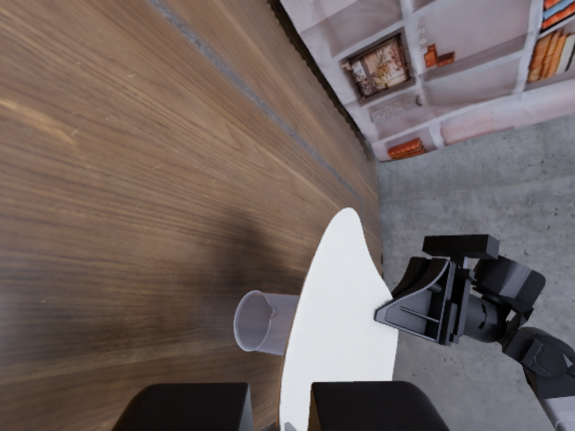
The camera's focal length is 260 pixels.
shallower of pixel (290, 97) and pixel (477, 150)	pixel (290, 97)
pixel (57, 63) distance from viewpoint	19.6 centimetres
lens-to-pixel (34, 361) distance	16.7 centimetres
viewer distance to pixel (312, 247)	51.7 centimetres
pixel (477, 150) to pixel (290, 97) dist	77.5 centimetres
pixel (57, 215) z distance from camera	18.5 centimetres
